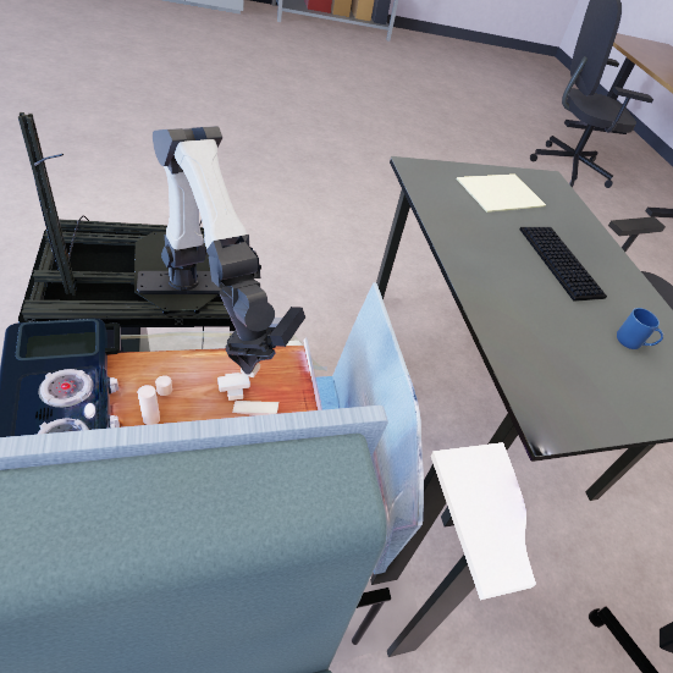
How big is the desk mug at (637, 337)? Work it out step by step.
Real size ≈ 11.9 cm
Opposite edges: (629, 349), (654, 315)
Size in pixels = √((654 − 629)² + (349 − 315)²) = 42 px
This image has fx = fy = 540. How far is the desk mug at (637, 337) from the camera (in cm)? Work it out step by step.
Depth = focal length × real size / size in pixels = 540 × 11.9 / 42 = 153.0 cm
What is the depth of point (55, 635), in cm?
64.0
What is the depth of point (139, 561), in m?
0.618
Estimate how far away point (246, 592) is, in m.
0.709
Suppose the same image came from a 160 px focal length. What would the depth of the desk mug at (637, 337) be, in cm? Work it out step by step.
Depth = focal length × real size / size in pixels = 160 × 11.9 / 42 = 45.3 cm
